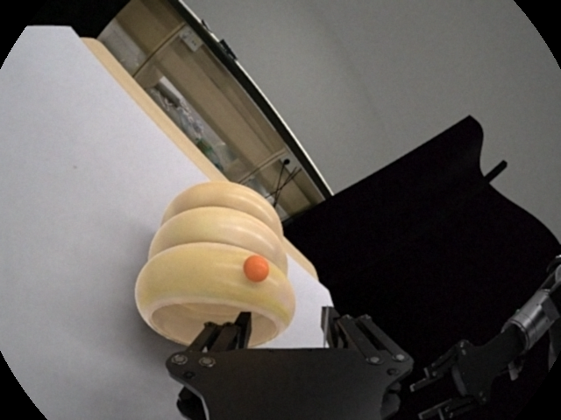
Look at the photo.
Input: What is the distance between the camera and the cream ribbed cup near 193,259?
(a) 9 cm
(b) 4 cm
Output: a
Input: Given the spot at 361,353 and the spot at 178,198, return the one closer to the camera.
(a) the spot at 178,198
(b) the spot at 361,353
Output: b
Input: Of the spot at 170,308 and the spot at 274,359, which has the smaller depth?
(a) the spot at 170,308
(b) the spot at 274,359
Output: b
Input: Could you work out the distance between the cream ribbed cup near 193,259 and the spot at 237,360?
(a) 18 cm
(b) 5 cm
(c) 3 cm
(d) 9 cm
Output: b
